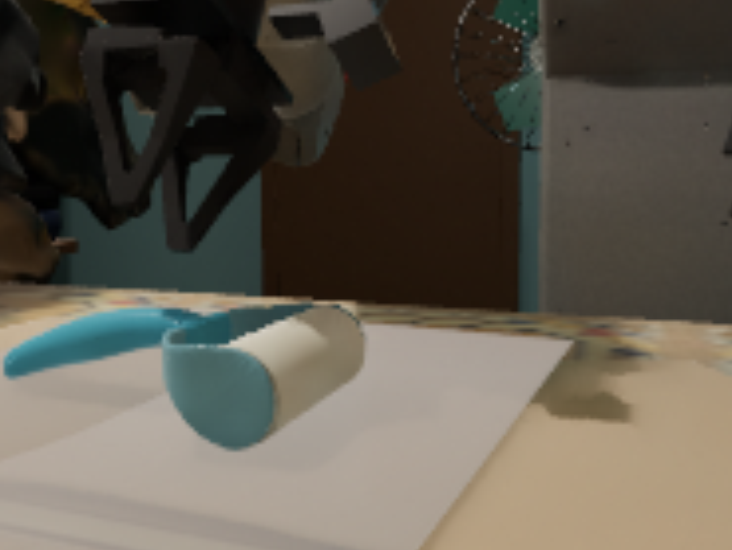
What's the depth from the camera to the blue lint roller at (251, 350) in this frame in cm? About 31.5 centimetres
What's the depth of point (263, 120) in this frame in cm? About 42.9 centimetres
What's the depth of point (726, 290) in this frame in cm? About 80.2 centimetres
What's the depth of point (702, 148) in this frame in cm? About 79.0 centimetres
